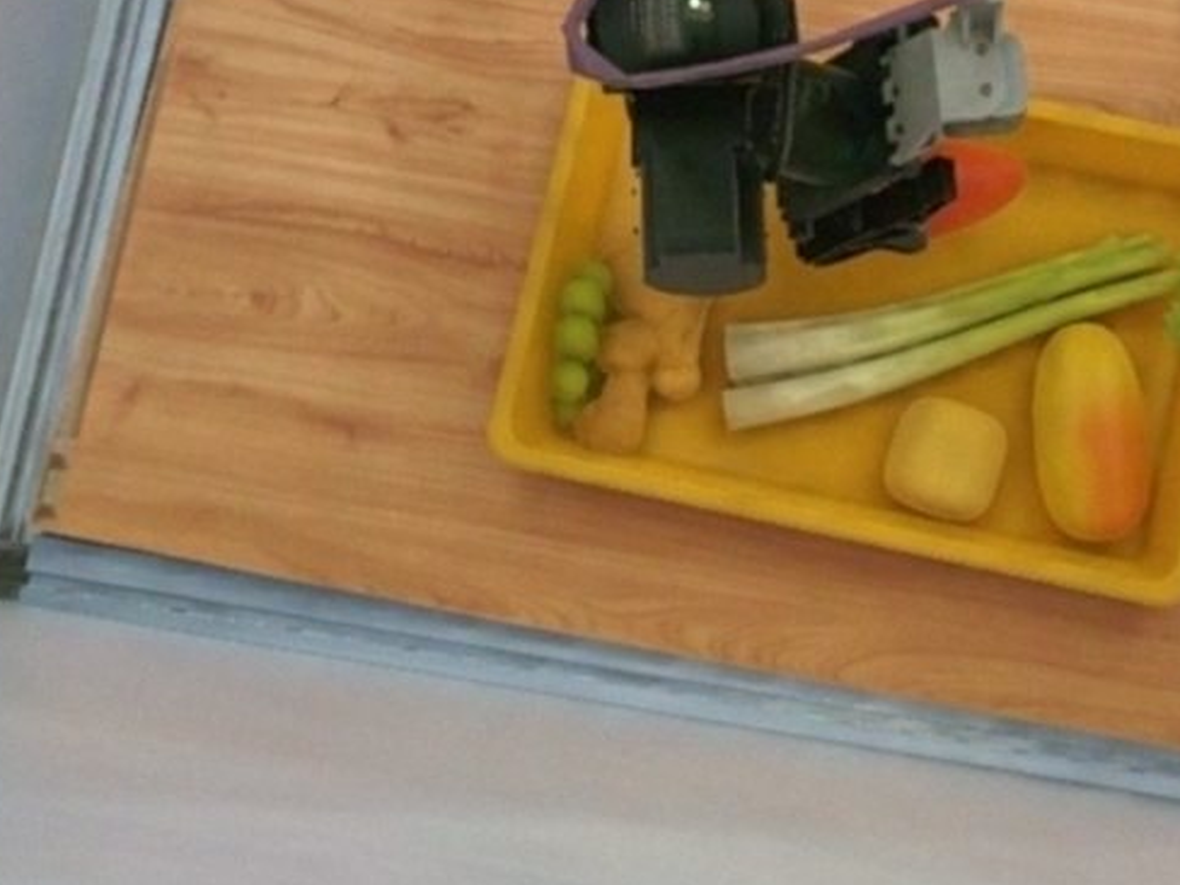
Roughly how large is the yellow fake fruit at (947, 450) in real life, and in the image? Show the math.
True size ≈ 6.1 cm
Edge pixels: (927, 512), (963, 404)
Size in pixels = √((963 − 927)² + (512 − 404)²) = 114 px
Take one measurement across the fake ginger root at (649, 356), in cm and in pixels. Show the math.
True size ≈ 5.5 cm
Edge pixels: (597, 348), (696, 364)
Size in pixels = √((696 − 597)² + (364 − 348)²) = 100 px
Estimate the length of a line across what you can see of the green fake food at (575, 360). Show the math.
True size ≈ 9.0 cm
Edge pixels: (563, 422), (594, 263)
Size in pixels = √((594 − 563)² + (422 − 263)²) = 162 px
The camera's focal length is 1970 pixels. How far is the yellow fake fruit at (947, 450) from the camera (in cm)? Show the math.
Depth = focal length × true size ÷ size in pixels = 1970 × 6.1 ÷ 114 = 105.4 cm
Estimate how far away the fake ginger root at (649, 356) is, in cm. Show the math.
Depth = focal length × true size ÷ size in pixels = 1970 × 5.5 ÷ 100 = 108.3 cm
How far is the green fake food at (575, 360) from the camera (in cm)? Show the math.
Depth = focal length × true size ÷ size in pixels = 1970 × 9.0 ÷ 162 = 109.4 cm
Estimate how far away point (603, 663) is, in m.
1.109
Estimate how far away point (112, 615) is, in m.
1.122
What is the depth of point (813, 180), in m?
0.962
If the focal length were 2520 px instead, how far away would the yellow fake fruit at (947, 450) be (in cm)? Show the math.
Depth = focal length × true size ÷ size in pixels = 2520 × 6.1 ÷ 114 = 134.8 cm
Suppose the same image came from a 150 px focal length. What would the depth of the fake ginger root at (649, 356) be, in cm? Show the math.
Depth = focal length × true size ÷ size in pixels = 150 × 5.5 ÷ 100 = 8.2 cm
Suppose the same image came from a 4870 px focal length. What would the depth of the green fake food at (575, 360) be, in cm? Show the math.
Depth = focal length × true size ÷ size in pixels = 4870 × 9.0 ÷ 162 = 270.6 cm
